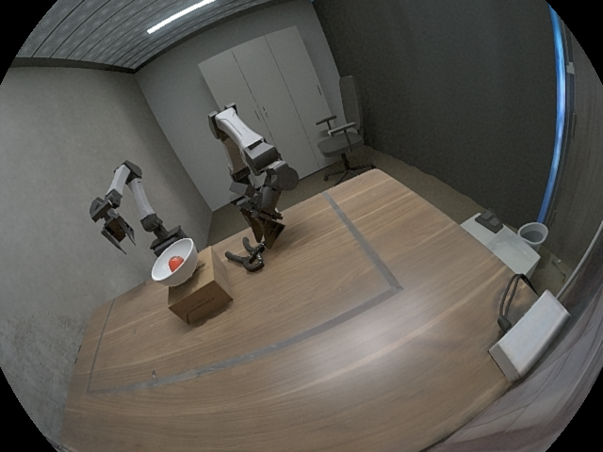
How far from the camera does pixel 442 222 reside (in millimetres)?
474

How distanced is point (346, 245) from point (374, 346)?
0.26 metres

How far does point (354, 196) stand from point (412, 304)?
0.40m

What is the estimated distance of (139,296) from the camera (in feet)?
2.34

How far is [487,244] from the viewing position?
3.096 feet

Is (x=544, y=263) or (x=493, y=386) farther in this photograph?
(x=544, y=263)

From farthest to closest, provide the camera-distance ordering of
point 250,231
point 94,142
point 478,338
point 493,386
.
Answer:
point 94,142 → point 250,231 → point 478,338 → point 493,386

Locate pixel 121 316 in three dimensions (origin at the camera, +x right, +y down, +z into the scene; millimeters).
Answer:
(-706, 356, 652)

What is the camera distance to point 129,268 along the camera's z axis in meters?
1.21

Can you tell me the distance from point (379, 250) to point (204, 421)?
518 mm

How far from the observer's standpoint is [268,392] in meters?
0.33

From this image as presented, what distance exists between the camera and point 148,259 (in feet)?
4.77

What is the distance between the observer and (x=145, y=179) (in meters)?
1.81

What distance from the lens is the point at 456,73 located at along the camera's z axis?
110.8 centimetres

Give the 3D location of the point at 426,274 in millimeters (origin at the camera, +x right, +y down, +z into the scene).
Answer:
(244, 95, 396)

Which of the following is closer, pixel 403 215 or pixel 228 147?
pixel 403 215

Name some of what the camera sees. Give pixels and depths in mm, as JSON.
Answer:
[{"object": "white box", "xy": [521, 337], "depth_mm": 189}, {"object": "black hand grip trainer", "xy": [254, 250], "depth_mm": 628}, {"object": "waste bin", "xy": [535, 239], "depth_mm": 900}, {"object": "brown cardboard box", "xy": [206, 276], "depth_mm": 507}, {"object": "white bowl", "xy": [163, 269], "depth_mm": 528}]

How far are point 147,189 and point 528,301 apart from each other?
96.19 inches
